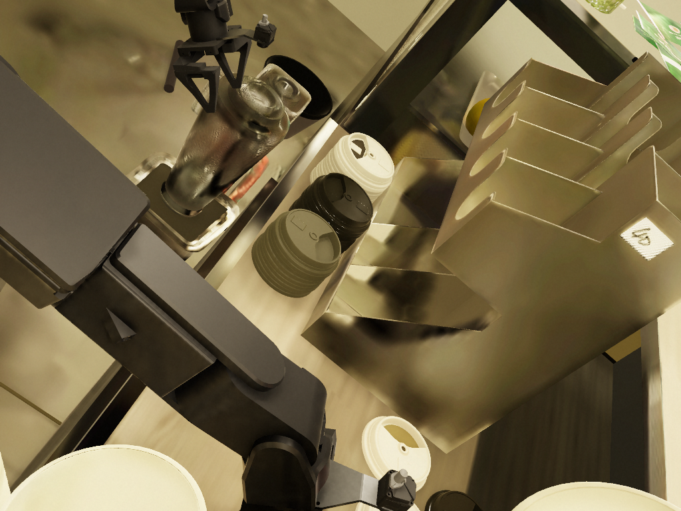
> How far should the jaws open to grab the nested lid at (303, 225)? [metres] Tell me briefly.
The nested lid at (303, 225): about 0.093 metres.
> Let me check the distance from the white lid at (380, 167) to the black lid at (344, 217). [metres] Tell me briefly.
It's about 0.133 metres.
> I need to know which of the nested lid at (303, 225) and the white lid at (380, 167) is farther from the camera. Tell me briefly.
The white lid is further.
